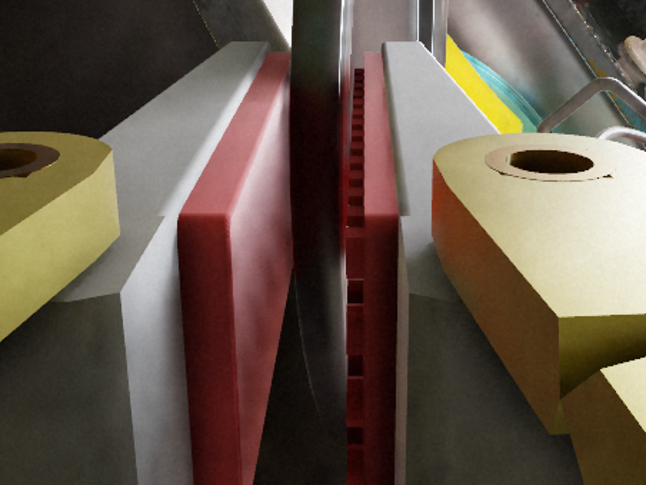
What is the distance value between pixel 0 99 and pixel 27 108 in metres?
0.03

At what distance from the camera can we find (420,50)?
0.10 meters

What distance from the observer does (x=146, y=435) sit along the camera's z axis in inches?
1.80

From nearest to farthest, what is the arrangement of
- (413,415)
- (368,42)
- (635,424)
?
(635,424)
(413,415)
(368,42)

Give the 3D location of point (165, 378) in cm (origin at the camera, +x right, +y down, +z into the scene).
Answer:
(-0.8, 0.7, 5.0)

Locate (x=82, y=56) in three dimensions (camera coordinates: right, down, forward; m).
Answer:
(-0.137, -0.106, 0.531)

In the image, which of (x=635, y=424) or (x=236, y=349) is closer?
(x=635, y=424)

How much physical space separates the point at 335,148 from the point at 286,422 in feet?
1.21

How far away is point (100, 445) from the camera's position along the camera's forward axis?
0.04 metres

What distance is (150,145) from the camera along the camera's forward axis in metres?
0.06

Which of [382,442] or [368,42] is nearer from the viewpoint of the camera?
[382,442]

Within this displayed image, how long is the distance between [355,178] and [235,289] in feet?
0.05

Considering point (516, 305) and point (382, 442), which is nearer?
point (516, 305)

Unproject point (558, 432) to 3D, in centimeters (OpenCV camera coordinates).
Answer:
(0.7, 0.6, 2.9)

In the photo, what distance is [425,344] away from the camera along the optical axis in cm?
4.1

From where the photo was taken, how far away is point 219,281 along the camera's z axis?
5.4 centimetres

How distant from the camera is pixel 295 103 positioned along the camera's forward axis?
3.54 inches

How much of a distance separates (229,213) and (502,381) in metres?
0.02

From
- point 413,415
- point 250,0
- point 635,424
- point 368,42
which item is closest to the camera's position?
point 635,424

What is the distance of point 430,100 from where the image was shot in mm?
76

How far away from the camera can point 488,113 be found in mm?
717
